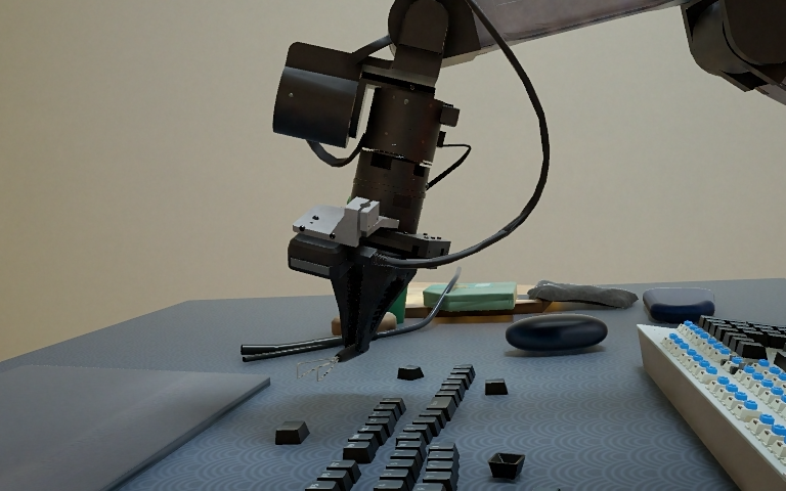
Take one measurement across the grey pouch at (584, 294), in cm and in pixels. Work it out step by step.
Real span ≈ 12.8 cm
Edges: (531, 288), (635, 301)
Span in the image = √((635 − 531)² + (301 − 288)²) = 105 px
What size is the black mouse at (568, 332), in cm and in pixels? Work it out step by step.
Real span ≈ 9.6 cm
Edges: (505, 332), (607, 332)
Span in the image = 607 − 505 = 102 px
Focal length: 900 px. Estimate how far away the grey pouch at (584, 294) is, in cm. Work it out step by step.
Depth = focal length × real span ÷ span in the image = 900 × 12.8 ÷ 105 = 109.7 cm
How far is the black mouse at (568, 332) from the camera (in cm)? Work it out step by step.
Depth = focal length × real span ÷ span in the image = 900 × 9.6 ÷ 102 = 84.7 cm
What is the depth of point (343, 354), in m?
0.695
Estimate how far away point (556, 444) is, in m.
0.568
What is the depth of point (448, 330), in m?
1.008
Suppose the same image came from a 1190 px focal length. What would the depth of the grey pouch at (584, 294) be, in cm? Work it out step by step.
Depth = focal length × real span ÷ span in the image = 1190 × 12.8 ÷ 105 = 145.1 cm
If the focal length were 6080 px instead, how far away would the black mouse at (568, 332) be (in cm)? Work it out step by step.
Depth = focal length × real span ÷ span in the image = 6080 × 9.6 ÷ 102 = 572.2 cm
